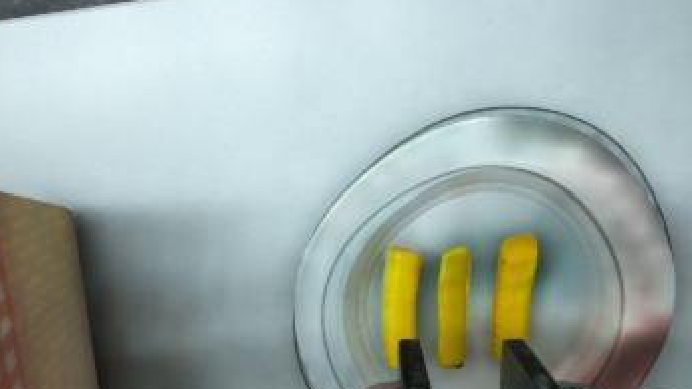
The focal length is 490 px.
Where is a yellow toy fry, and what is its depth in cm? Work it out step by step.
Location: (448, 333)
Opposite edges: (449, 368), (456, 247)
Span in the image = √((456 - 449)² + (368 - 247)²) = 121 px
Actual span ≈ 5.3 cm
Depth = focal length × actual span / span in the image = 490 × 5.3 / 121 = 21.5 cm
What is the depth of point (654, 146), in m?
0.202
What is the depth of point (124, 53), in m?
0.190
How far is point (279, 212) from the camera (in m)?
0.206
